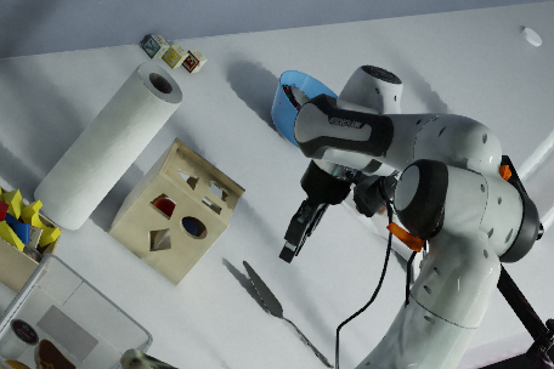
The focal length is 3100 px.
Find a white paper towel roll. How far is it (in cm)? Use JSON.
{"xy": [112, 157], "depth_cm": 474.0}
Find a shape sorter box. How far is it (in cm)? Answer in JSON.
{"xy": [141, 214], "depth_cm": 486.3}
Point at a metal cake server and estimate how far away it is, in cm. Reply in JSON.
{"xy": [260, 285], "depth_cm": 506.0}
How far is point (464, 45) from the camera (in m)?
6.36
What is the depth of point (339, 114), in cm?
465.6
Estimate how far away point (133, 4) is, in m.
5.26
